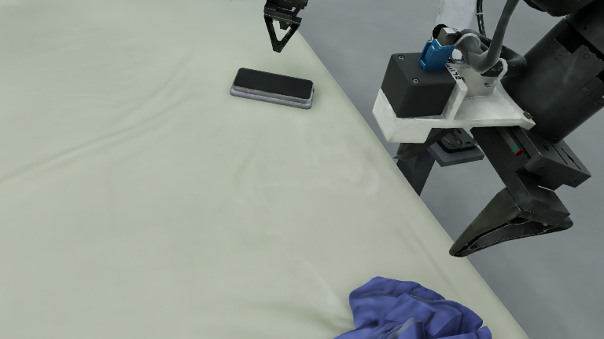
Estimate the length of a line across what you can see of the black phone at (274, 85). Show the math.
Real span ≈ 15.4 cm
Edge pixels: (235, 78), (312, 93)
Span in the image = √((312 - 235)² + (93 - 78)²) = 78 px
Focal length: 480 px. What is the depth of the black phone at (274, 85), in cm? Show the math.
Distance = focal length · real span / span in the image = 480 · 15.4 / 78 = 94.8 cm
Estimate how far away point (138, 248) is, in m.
0.639
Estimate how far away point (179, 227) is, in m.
0.675
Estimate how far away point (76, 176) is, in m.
0.719
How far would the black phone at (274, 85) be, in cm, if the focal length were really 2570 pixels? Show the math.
Distance = focal length · real span / span in the image = 2570 · 15.4 / 78 = 507.4 cm
